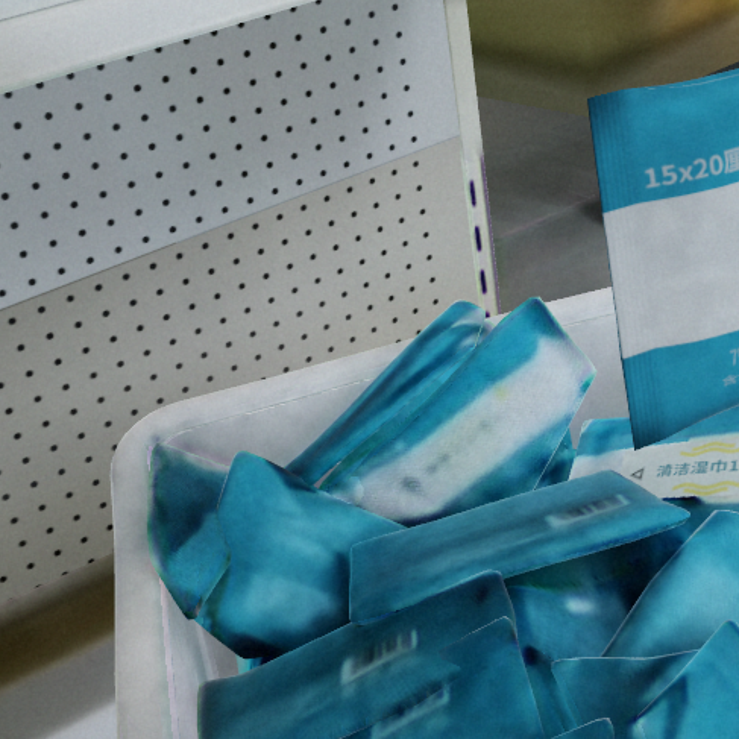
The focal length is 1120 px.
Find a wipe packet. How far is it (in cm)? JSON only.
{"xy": [478, 542], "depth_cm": 40.9}
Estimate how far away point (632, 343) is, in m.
0.263
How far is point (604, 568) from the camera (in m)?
0.404
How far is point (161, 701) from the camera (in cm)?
35.6
